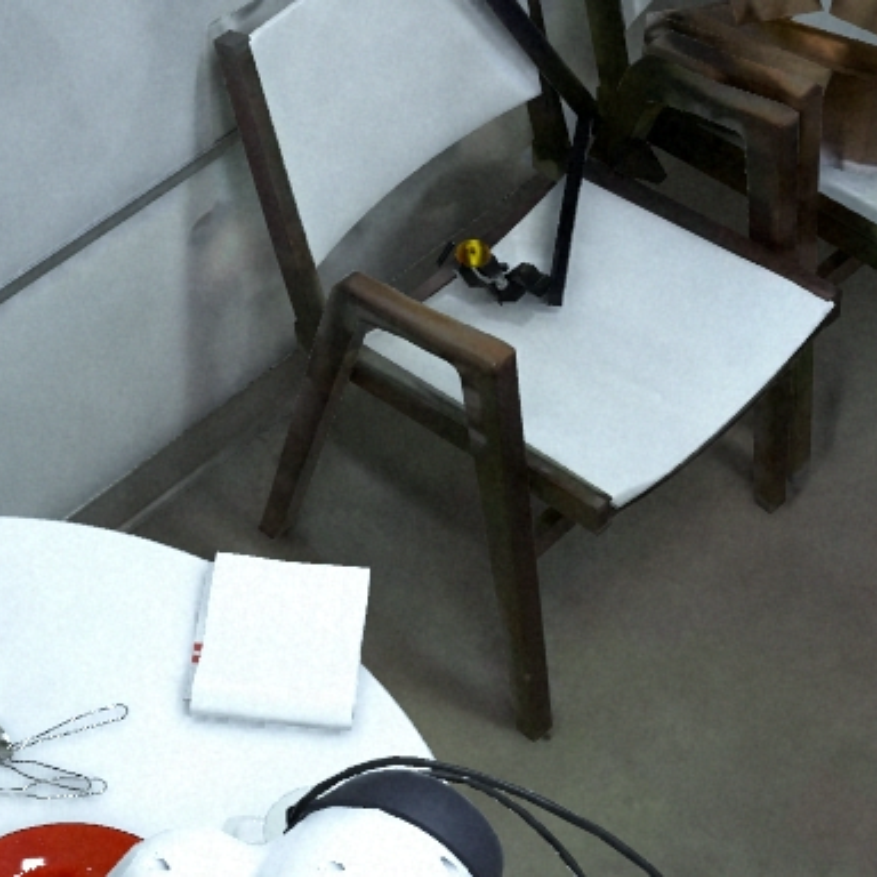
Input: Please tell me whether the armchair at pixel x=679, y=309 or the white cloth at pixel x=256, y=665 is farther from the camera.
Output: armchair
Input: Tell me if the white cloth at pixel x=256, y=665 would slide into a 0.07 metres opening without touching the sides.
Output: No.
Input: Work out how far the white cloth at pixel x=256, y=665 is from the armchair at pixel x=679, y=309. Use m. No need to be exact. Digits only.
Output: 0.9
